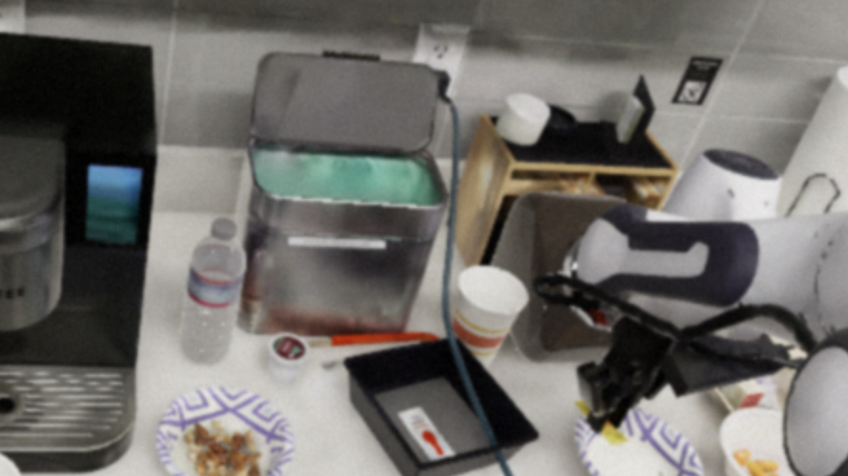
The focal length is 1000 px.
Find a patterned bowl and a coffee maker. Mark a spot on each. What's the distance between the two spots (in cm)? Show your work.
Patterned bowl: at (188, 459), depth: about 109.2 cm
Coffee maker: at (44, 113), depth: about 98.9 cm
Difference in the image plane: about 38.6 cm
Depth difference = 109.2 - 98.9 = 10.3 cm
Straight-line distance = sqrt(difference in the image plane^2 + depth difference^2) = sqrt(38.6^2 + 10.3^2) = 40.0 cm
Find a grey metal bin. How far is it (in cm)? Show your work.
Location: (352, 138)
Edge pixels: (341, 51), (341, 336)
Apparent size = 336 - 51 = 285 px
Actual size: about 35.6 cm
Distance = focal length * actual size / apparent size = 1000 * 35.6 / 285 = 124.9 cm
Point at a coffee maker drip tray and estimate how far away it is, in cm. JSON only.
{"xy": [96, 431], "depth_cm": 105.4}
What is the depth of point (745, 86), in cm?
148.4
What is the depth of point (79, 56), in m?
1.090
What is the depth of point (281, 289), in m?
1.225
